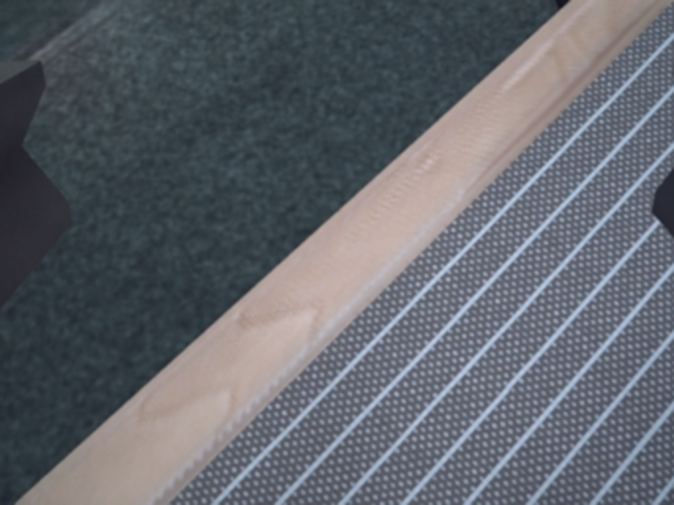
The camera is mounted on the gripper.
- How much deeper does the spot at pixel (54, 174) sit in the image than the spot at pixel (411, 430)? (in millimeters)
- Around 780mm
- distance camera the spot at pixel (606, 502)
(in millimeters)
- Around 216mm
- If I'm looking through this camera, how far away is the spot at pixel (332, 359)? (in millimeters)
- Around 232mm
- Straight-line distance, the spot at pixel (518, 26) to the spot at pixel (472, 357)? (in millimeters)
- Around 930mm
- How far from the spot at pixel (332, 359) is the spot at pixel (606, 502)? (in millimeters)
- Around 88mm
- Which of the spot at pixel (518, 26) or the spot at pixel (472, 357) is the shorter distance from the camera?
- The spot at pixel (472, 357)
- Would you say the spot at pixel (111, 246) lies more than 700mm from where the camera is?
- Yes
